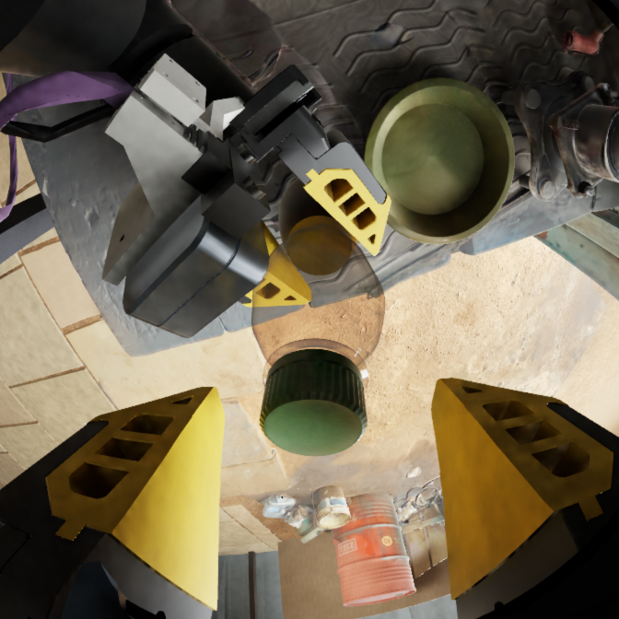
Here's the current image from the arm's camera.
how far do my fingers have to go to hit the metal rod assembly, each way

Right 0.181 metres / up 0.095 metres / forward 0.150 metres.

fingertips to the drip pan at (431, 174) under 0.09 metres? Answer yes or no.

No.

to reach point (105, 29) the gripper should move how much each direction in its frame

Left 0.072 metres / up 0.112 metres / forward 0.036 metres.

so is point (415, 128) left of the tool tip or what
Answer yes or no.

No.

